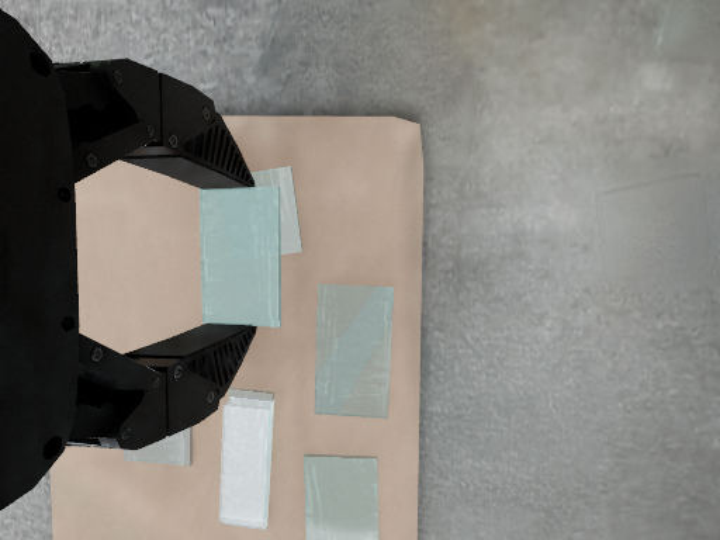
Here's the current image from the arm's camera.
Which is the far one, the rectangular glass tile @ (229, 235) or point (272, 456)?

Point (272, 456).

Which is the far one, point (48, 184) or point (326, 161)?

Point (326, 161).

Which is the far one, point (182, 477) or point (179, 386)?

Point (182, 477).

